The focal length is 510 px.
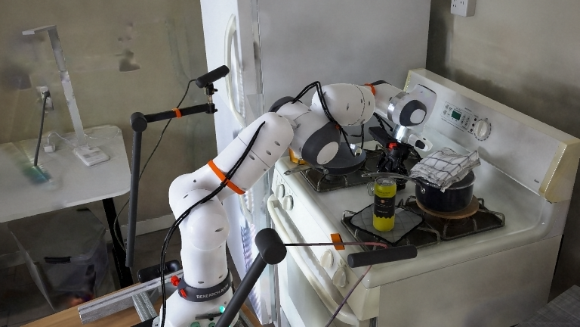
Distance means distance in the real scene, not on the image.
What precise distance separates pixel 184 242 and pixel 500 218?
93.9 cm

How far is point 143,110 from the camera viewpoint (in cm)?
287.2

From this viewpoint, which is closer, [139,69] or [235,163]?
[235,163]

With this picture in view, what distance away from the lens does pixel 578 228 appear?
1624mm

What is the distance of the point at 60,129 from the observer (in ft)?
8.983

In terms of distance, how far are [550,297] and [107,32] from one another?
2.324m

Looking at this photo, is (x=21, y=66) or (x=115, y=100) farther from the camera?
(x=115, y=100)

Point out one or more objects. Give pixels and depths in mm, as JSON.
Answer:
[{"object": "white checkered towel", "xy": [450, 166], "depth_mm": 1450}, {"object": "storage box", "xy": [64, 277], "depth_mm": 2455}, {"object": "desk lamp", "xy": [95, 157], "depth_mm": 2392}, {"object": "grey potholder", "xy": [394, 235], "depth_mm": 1401}, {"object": "yellow can", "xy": [385, 218], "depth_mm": 1396}]

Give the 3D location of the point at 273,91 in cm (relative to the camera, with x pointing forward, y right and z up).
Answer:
(185.9, -6.1, 25.8)

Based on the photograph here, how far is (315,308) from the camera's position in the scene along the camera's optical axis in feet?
5.632

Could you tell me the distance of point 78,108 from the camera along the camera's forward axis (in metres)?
2.733

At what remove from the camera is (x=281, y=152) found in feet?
3.998

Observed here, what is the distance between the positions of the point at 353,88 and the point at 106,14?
178.0cm

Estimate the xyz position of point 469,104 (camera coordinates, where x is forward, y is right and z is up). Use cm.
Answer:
(166.8, 58.1, 19.0)

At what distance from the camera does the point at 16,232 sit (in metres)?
2.615

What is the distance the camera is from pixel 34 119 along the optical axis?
2668 mm

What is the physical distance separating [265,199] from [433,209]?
2.467 feet

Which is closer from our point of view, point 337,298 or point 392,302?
point 392,302
